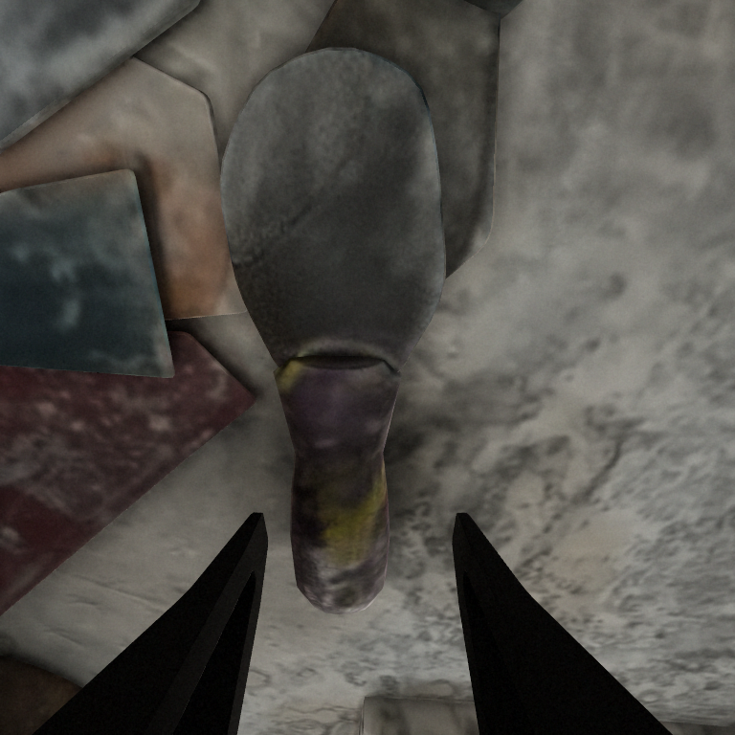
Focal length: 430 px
Give the depth of the purple handled scraper near (326, 271) relative to the camera. [millimetres] Leave out the unit.

107

Check whether the distance from the camera to point (228, 340) exceeds 290 mm. Answer yes or no.

no

Give an estimate of the distance between point (185, 217) and the purple handled scraper near (326, 271). [millimetres] Leave out the unit.

39

Estimate the distance that separates point (660, 484) and point (294, 15). [millimetres] Leave out the unit.

182

In this picture, how far from the camera is point (426, 686) (millimetres)? Leave out the unit.

218

Out of point (660, 484) and point (185, 217), which one is the farther away?

point (660, 484)

camera to point (506, 279) distance pls
[millimetres] Leave out the unit.

121

Check whether point (372, 473) lies at a greater depth than point (294, 15). Answer yes or no.

yes

